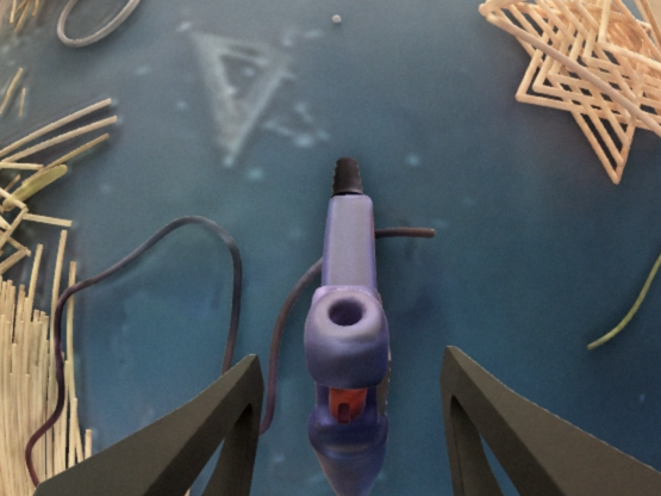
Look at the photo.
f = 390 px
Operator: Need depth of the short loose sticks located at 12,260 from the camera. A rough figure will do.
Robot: About 20 cm
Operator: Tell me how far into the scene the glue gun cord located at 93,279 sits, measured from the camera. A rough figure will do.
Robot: About 19 cm
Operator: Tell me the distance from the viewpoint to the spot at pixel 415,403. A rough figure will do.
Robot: About 17 cm
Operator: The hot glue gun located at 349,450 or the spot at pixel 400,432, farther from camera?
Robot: The spot at pixel 400,432
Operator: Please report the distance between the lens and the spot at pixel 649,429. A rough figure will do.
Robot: About 16 cm
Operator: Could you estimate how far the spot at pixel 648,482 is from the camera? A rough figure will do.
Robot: About 4 cm
